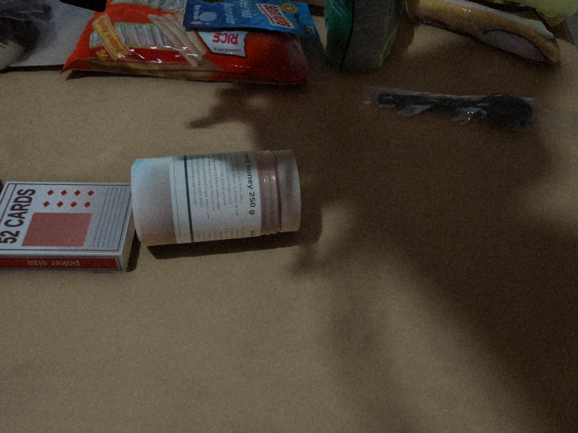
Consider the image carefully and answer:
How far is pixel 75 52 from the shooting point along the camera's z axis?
51.7cm

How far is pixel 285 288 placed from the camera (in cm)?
37.6

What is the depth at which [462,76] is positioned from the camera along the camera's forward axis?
55.5 cm

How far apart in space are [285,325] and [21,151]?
0.839ft

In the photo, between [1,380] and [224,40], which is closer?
[1,380]

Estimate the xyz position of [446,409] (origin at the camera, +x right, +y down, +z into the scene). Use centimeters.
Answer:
(8.7, 10.7, 32.4)

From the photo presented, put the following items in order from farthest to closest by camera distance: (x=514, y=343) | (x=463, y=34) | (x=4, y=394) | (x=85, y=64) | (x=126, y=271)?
(x=463, y=34)
(x=85, y=64)
(x=126, y=271)
(x=514, y=343)
(x=4, y=394)

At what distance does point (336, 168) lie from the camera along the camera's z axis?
458 mm

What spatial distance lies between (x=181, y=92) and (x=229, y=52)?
54 mm

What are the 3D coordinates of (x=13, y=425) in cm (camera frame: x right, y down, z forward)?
(-14.4, 10.9, 30.7)

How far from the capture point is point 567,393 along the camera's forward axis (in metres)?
0.334

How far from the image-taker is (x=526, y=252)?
1.333 ft

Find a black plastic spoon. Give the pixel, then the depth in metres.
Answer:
(458, 107), 0.505 metres

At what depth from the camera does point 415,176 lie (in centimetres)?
45.5

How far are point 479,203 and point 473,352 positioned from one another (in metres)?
0.131

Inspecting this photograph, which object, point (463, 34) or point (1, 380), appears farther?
point (463, 34)

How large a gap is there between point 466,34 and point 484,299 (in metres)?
0.338

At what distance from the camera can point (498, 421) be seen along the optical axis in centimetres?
32.1
